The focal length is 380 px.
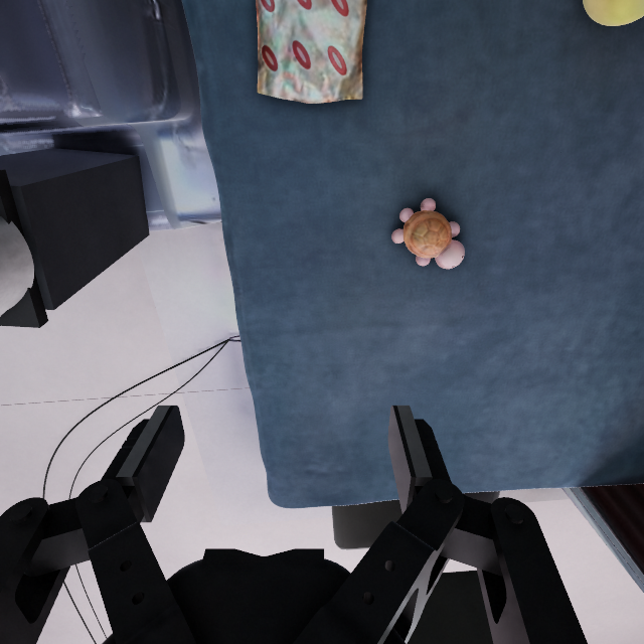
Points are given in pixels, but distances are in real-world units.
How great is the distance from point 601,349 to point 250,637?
577 mm

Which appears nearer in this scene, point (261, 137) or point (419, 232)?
point (261, 137)

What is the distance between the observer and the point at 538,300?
1.538 feet

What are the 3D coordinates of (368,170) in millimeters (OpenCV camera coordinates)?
(48, -154, 389)

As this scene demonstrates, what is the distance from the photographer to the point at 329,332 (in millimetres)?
478

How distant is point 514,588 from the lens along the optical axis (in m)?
0.089

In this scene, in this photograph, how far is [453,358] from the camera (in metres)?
0.506

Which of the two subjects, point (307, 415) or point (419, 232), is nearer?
point (419, 232)

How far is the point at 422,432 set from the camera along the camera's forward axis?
14.2 centimetres

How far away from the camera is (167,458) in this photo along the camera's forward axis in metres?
0.142

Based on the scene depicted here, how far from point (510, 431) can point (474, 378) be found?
12.5 centimetres

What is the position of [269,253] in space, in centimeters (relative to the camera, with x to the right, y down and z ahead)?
(-5.9, -7.7, 42.6)

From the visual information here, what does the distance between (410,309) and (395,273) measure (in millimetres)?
52

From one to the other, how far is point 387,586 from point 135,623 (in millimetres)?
54

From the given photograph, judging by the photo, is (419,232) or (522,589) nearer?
(522,589)

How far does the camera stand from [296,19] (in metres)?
0.307

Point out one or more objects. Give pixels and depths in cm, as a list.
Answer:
- toy turtle (423,236): 39.6 cm

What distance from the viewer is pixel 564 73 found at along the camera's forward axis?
0.355 metres
